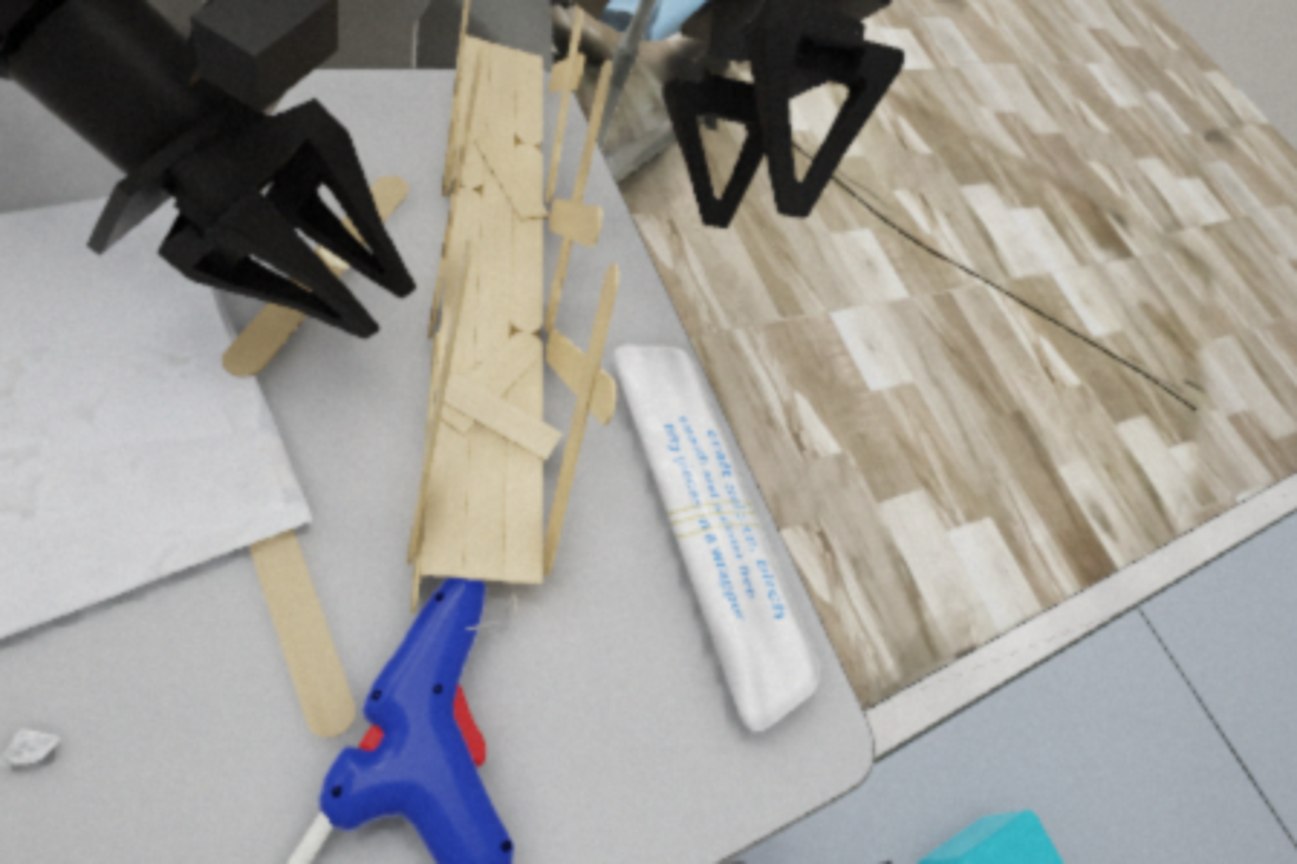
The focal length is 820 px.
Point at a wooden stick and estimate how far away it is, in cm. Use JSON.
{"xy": [298, 614], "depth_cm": 35.3}
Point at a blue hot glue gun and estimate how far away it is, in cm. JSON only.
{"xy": [414, 767], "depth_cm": 32.1}
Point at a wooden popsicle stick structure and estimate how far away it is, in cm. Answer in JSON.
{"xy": [495, 192], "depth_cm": 49.5}
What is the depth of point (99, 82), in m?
0.296
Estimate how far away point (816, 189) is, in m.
0.361
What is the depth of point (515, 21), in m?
0.981
